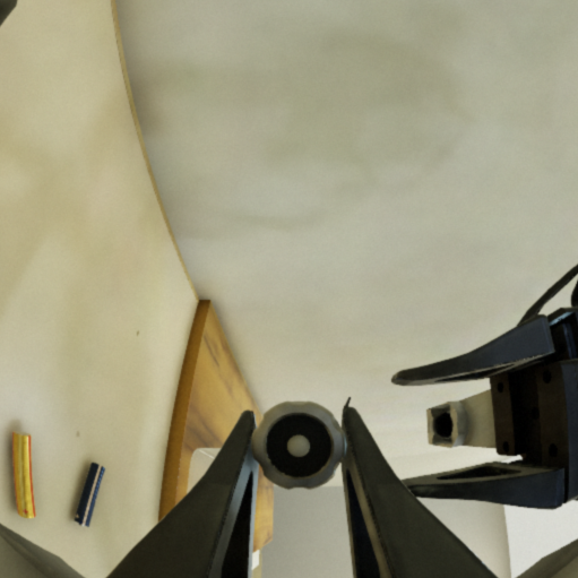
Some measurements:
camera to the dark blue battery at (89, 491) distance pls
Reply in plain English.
Somewhere near 13.8 cm.
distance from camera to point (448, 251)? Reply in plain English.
That's 30.5 cm.
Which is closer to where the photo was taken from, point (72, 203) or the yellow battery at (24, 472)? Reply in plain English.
It's the yellow battery at (24, 472).
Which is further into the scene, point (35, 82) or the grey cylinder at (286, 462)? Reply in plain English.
Point (35, 82) is more distant.
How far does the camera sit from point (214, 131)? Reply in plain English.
About 22.4 cm from the camera.
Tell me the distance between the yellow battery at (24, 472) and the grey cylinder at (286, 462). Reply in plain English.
Around 13.3 cm.
